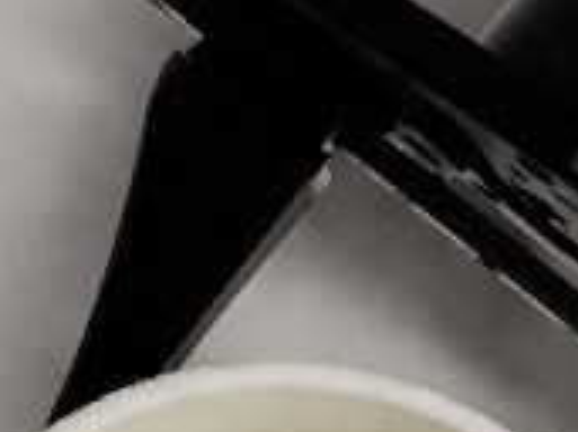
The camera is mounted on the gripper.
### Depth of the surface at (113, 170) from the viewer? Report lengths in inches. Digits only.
8.1

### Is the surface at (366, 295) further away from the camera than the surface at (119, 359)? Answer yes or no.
Yes.

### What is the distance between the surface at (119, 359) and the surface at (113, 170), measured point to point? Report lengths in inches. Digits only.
2.4

